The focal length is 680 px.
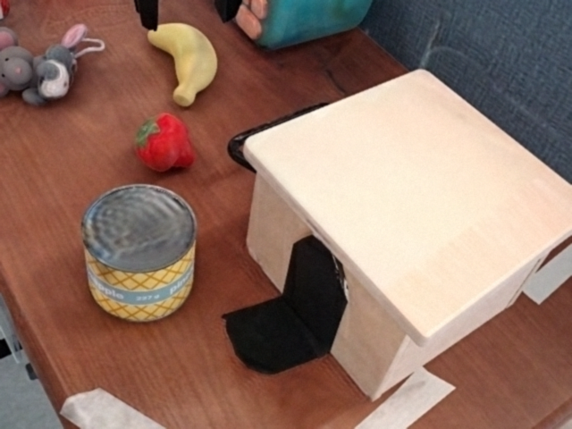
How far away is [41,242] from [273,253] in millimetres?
151

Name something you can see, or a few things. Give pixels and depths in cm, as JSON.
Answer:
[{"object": "drawer", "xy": [349, 232], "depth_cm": 35.0}, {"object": "yellow banana", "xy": [186, 43], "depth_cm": 55.4}, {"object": "red fruit", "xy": [162, 150], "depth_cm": 47.0}, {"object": "tin can", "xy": [114, 229], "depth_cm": 39.4}]

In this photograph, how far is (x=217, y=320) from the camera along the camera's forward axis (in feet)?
1.389

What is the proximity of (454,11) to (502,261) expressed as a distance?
11.23 inches

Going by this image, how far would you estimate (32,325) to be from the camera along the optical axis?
1.322ft

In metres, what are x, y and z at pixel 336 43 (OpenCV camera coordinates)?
(0.047, -0.159, 0.636)

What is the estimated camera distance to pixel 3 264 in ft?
1.402

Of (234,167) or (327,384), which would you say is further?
(234,167)

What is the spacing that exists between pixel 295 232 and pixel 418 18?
29.3 centimetres

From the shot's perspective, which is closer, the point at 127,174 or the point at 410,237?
the point at 410,237

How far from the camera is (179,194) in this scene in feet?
1.595

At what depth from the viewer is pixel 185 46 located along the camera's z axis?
0.553 meters

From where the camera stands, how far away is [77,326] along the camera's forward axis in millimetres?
407

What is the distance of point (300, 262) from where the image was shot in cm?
40.4

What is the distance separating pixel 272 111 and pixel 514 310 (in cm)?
24.4

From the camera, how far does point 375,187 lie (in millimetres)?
375

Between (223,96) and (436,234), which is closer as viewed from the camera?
(436,234)

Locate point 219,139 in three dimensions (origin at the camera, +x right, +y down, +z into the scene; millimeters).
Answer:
(-52, -58, 529)
